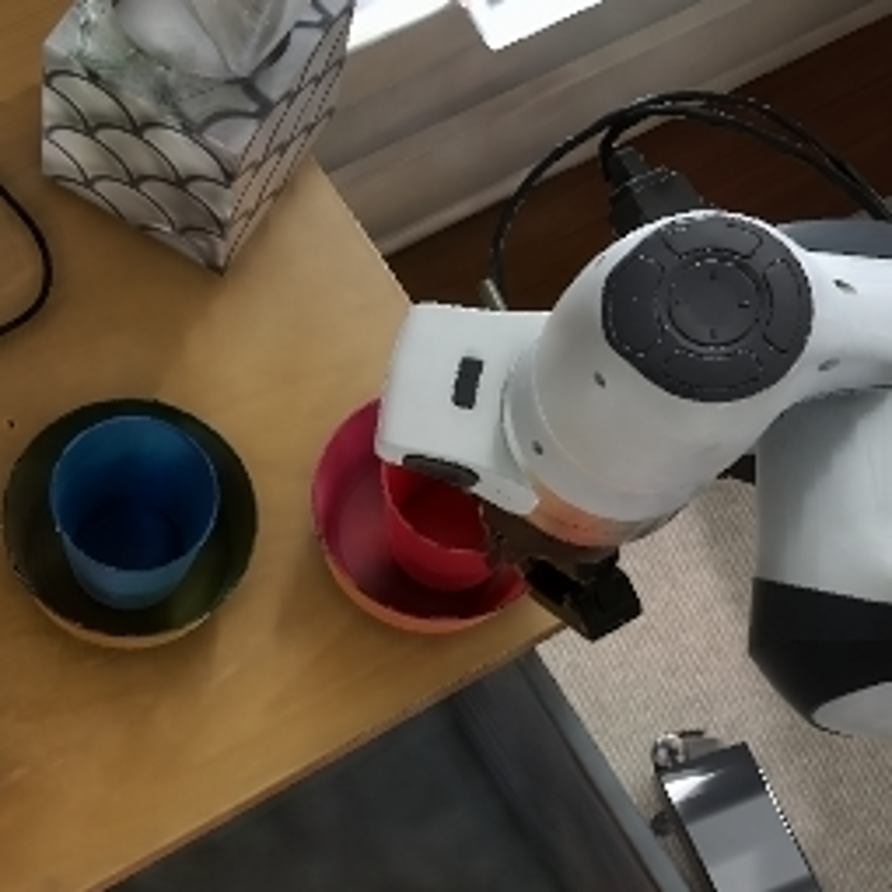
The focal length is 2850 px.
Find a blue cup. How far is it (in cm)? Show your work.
Pixel: (134, 473)
Endpoints: (109, 420), (167, 593)
Size in the image = sqrt((167 - 109)^2 + (593 - 420)^2) = 182 px
Actual size ≈ 8.6 cm
Distance = focal length * actual size / size in the image = 2850 * 8.6 / 182 = 134.7 cm
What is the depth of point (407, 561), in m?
1.354
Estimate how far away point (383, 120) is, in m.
2.093
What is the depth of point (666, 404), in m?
0.978
